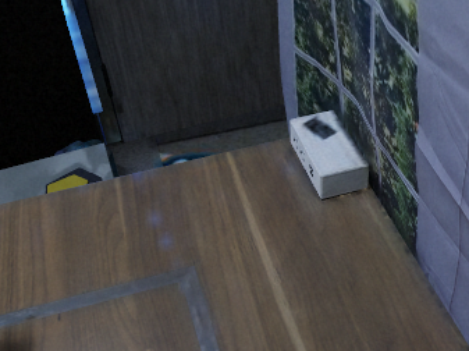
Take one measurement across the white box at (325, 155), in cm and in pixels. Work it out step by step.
Actual size ≈ 8.1 cm
Opposite edges: (304, 167), (353, 140)
Apparent size = √((353 − 304)² + (167 − 140)²) = 56 px
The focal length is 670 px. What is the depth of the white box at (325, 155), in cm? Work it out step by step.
Depth = focal length × actual size ÷ apparent size = 670 × 8.1 ÷ 56 = 96.9 cm
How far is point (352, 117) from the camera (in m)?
1.00
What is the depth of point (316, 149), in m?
0.95
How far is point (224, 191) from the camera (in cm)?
96.6
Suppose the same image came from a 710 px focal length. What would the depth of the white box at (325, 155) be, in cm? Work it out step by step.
Depth = focal length × actual size ÷ apparent size = 710 × 8.1 ÷ 56 = 102.7 cm
